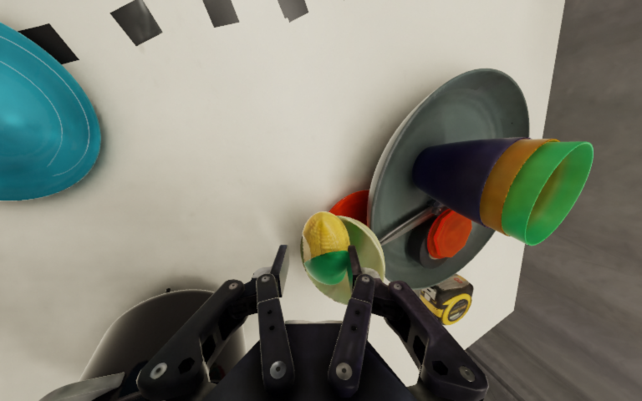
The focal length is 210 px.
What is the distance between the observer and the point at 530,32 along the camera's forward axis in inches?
9.70

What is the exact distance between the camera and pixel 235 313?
12.6 centimetres

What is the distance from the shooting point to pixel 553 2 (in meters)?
0.244

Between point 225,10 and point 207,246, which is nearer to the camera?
point 225,10

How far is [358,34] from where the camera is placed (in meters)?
0.178

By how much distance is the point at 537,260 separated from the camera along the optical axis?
2.744ft

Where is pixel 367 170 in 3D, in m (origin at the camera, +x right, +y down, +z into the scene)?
(0.050, -0.033, 0.228)

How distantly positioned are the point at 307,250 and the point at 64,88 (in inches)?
7.10

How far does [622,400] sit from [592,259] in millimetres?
626

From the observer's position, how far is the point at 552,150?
0.445 feet

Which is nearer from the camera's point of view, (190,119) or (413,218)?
(190,119)

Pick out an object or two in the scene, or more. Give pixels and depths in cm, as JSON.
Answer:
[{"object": "green cup", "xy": [534, 206], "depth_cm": 18.4}, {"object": "toy corn", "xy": [329, 242], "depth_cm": 15.8}, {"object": "utensil", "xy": [427, 215], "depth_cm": 25.4}, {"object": "dark blue cup", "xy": [449, 164], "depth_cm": 18.6}, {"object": "orange cup", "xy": [492, 217], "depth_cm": 15.9}]

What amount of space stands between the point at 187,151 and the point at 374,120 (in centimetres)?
16.9

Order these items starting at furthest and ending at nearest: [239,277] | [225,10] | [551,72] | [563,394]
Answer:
[563,394] → [551,72] → [239,277] → [225,10]

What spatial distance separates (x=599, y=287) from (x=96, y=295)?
1243 millimetres

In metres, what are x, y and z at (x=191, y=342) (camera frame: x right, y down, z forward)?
(-0.058, 0.064, 0.094)

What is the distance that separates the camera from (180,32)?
138 millimetres

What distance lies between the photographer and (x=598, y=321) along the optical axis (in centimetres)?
78.5
